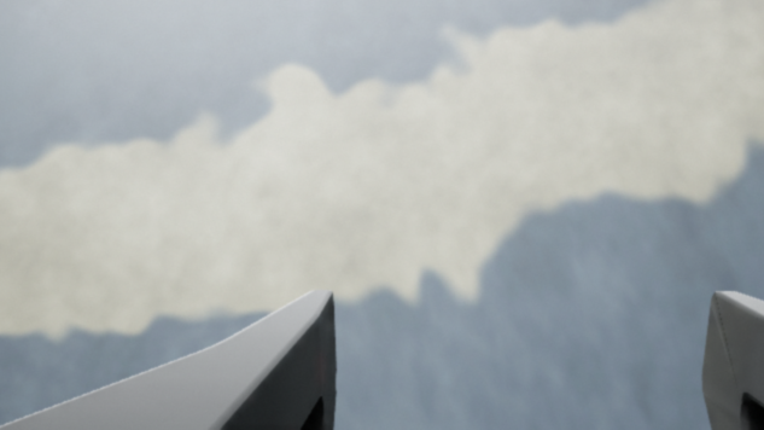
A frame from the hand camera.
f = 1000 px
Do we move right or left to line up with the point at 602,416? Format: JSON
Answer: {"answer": "right"}
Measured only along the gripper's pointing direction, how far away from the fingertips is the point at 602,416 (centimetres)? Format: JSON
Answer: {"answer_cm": 11.5}
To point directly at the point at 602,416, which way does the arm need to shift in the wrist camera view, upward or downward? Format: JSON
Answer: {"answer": "down"}
